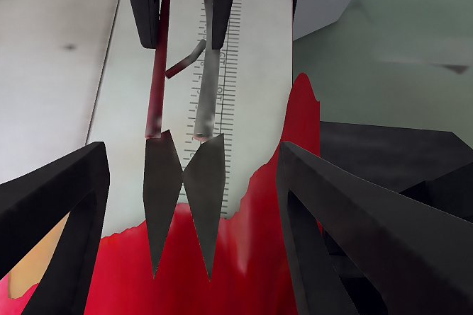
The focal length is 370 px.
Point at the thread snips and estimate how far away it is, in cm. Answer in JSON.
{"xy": [211, 169], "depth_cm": 11.1}
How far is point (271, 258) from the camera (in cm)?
18.2
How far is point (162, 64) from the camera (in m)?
0.122
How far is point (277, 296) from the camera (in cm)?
17.5
